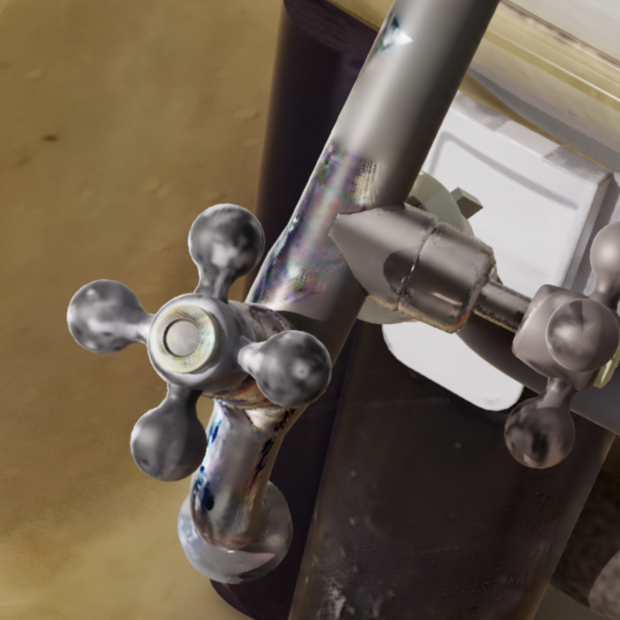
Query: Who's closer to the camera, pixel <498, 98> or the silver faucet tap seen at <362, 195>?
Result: The silver faucet tap seen at <362, 195>
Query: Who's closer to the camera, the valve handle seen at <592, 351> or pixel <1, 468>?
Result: The valve handle seen at <592, 351>
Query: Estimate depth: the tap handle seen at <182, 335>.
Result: 50.5 cm
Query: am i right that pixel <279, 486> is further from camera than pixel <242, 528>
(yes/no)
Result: Yes
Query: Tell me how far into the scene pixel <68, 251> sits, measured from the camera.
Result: 98.8 cm
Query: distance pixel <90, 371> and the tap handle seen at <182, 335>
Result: 54.6 cm
